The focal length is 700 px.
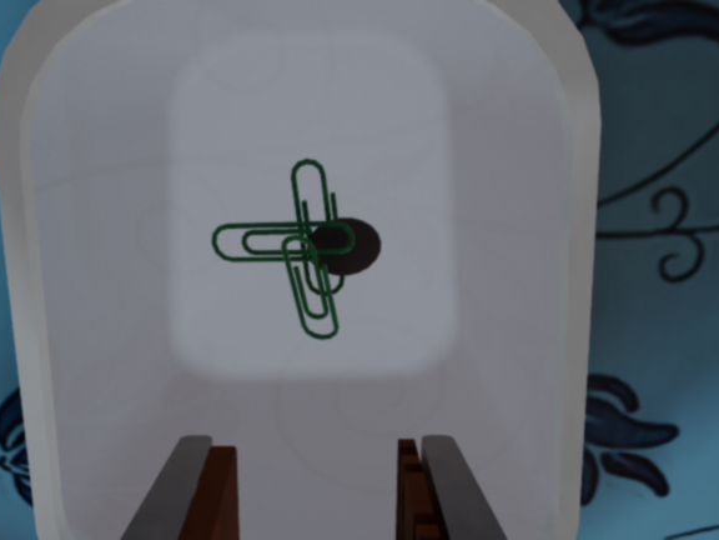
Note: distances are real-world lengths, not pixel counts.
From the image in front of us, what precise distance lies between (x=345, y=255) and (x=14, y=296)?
63mm

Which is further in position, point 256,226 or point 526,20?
point 256,226

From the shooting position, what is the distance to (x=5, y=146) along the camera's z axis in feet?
0.268

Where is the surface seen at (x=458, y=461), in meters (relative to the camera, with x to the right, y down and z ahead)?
(0.011, 0.022, 0.081)

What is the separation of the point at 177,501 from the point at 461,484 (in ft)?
0.099

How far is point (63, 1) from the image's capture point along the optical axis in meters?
0.075

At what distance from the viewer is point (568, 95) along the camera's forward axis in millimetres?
81

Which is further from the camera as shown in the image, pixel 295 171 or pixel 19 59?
pixel 295 171

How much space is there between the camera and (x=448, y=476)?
0.078 metres

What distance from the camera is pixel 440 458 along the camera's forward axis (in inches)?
3.23

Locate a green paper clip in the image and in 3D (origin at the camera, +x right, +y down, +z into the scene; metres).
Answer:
[288, 266], at (-0.014, -0.001, 0.133)

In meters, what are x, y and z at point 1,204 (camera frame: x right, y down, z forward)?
(-0.044, -0.008, 0.085)

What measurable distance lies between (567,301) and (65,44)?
6.9 centimetres

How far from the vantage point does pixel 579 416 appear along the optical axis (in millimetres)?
101

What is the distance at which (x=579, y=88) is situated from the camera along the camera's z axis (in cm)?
8.1

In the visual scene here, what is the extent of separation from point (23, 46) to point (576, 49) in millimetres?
62

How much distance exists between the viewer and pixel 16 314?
91mm

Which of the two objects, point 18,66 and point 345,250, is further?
point 345,250
